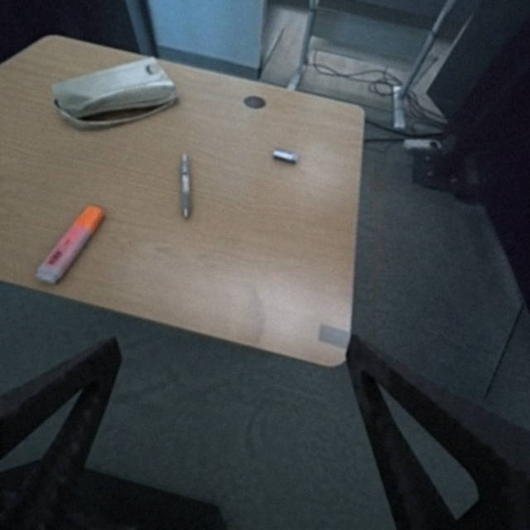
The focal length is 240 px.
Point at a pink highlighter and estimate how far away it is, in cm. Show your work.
Location: (74, 238)
Opposite edges: (43, 280), (98, 207)
Size in pixels = √((98 − 43)² + (280 − 207)²) = 91 px
Actual size ≈ 12.2 cm
Depth = focal length × actual size ÷ size in pixels = 240 × 12.2 ÷ 91 = 32.2 cm
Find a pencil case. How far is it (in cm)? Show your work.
Location: (152, 86)
Opposite edges: (58, 111), (171, 80)
Size in pixels = √((171 − 58)² + (111 − 80)²) = 117 px
Actual size ≈ 21.6 cm
Depth = focal length × actual size ÷ size in pixels = 240 × 21.6 ÷ 117 = 44.3 cm
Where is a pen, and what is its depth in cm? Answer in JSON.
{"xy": [185, 206], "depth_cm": 38.3}
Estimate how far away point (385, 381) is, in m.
0.08
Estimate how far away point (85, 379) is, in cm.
8.1
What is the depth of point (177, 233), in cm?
37.2
